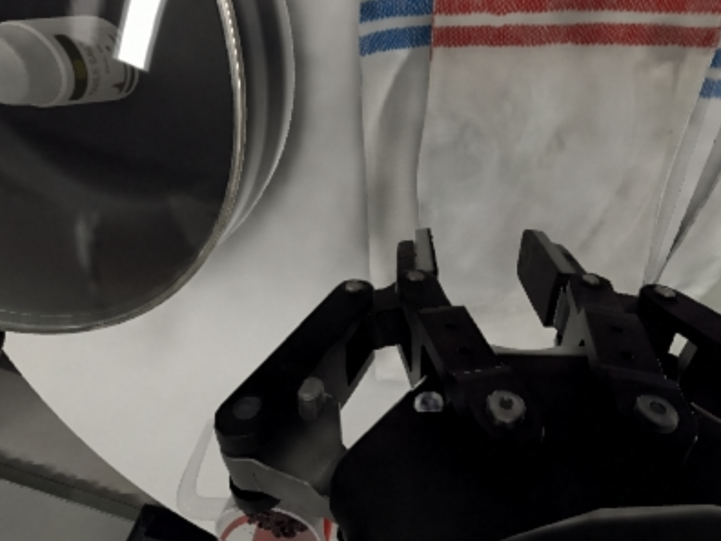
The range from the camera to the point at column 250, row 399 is 3 in.
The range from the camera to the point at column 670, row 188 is 9 in.
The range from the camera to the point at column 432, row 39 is 8 in.
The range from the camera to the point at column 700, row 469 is 3 in.
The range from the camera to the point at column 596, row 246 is 10 in.
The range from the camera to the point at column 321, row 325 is 4 in.
